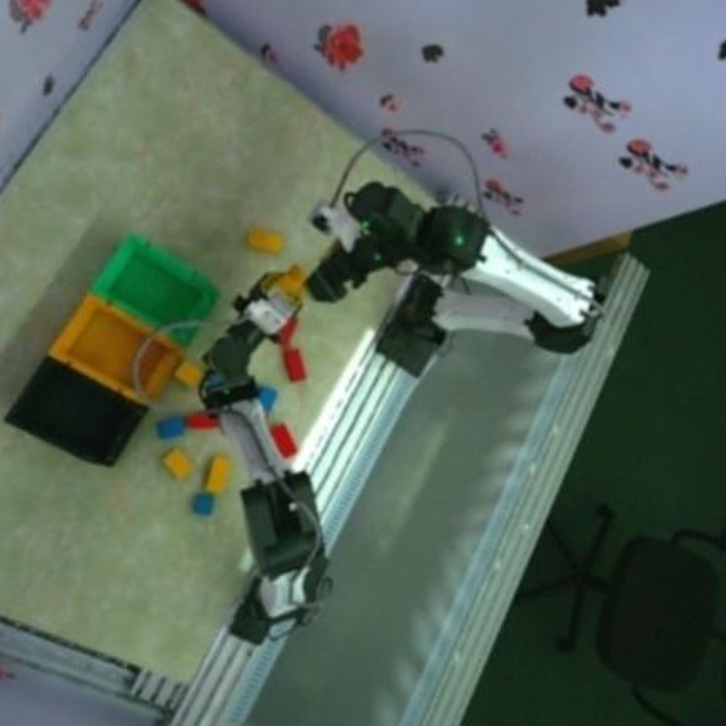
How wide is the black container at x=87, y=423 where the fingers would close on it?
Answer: Around 12 cm.
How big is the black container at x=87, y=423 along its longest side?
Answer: Around 18 cm.
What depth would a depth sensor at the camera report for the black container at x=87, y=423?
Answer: Around 91 cm.
